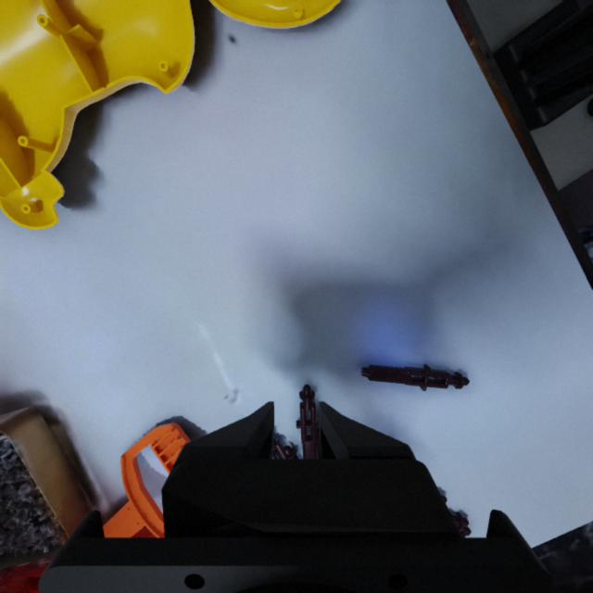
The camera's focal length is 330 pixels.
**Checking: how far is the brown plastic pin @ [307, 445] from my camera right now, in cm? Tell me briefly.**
Estimated at 20.7 cm.

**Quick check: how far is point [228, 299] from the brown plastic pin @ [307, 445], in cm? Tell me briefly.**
approx 10.3 cm

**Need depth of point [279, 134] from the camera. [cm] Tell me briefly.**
Roughly 17.1 cm from the viewpoint.

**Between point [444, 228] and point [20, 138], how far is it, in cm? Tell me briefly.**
Around 20.8 cm.

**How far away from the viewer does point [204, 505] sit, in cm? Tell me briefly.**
Looks like 8.0 cm.

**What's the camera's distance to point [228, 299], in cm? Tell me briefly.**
Roughly 19.2 cm.

